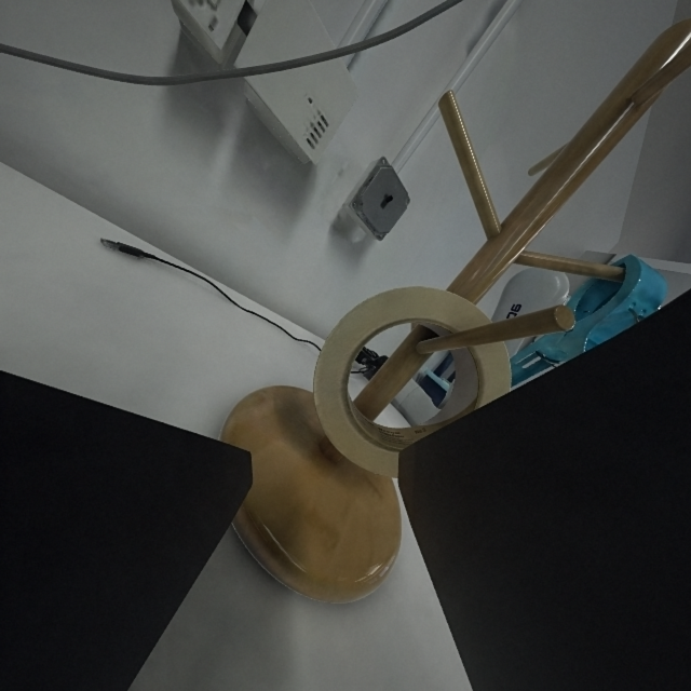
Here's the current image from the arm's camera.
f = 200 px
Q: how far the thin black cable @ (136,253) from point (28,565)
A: 36.2 cm.
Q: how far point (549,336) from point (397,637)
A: 21.4 cm.
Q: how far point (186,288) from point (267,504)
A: 30.0 cm.
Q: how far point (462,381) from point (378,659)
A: 14.3 cm.
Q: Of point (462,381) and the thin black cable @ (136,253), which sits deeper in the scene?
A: The thin black cable @ (136,253).
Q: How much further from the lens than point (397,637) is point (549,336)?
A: 5.0 cm.
